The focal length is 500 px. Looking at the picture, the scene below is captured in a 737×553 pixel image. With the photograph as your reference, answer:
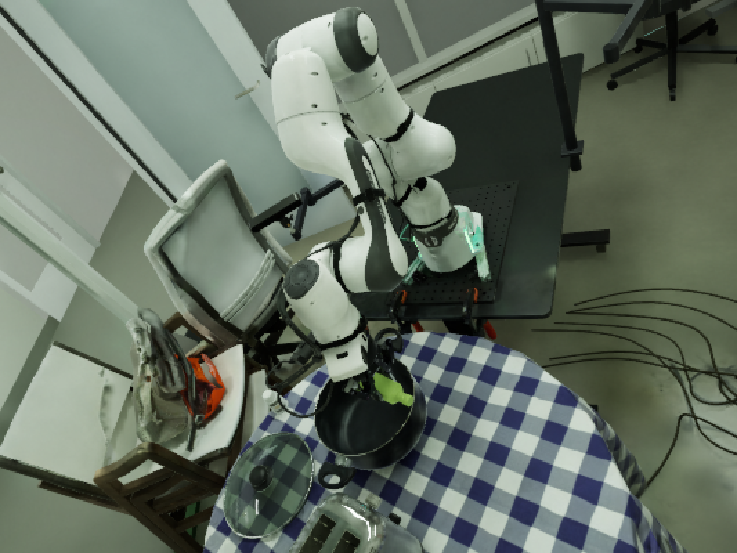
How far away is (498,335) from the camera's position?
2088 mm

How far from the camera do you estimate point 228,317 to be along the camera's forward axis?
5.941ft

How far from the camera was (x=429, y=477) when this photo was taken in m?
1.026

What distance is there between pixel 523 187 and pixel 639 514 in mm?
916

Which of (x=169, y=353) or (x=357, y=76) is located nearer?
(x=357, y=76)

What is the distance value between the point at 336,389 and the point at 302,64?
0.729 metres

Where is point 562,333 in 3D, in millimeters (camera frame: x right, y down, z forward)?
(758, 225, 1962)

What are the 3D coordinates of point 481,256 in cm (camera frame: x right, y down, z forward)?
(29.7, -5.3, 131.3)

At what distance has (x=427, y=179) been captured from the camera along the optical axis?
1.233 metres

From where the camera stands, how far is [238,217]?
1.820 m

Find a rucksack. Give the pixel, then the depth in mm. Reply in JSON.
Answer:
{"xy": [155, 411], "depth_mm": 1631}

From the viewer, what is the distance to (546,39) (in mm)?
1260

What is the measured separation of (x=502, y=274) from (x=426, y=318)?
22.6cm

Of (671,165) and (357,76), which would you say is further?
(671,165)

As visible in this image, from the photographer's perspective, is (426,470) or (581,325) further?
(581,325)

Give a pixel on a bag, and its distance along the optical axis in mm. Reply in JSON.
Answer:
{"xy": [215, 394], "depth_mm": 1685}

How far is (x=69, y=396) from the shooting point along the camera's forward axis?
5.615 feet

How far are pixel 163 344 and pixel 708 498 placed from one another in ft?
5.733

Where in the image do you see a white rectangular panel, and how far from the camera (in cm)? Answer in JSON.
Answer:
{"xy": [68, 396], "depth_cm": 170.8}

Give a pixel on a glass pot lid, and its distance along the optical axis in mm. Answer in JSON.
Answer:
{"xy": [268, 466], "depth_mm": 1179}

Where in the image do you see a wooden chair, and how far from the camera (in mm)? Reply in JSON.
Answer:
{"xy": [161, 488], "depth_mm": 1512}

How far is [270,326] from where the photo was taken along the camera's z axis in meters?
2.141
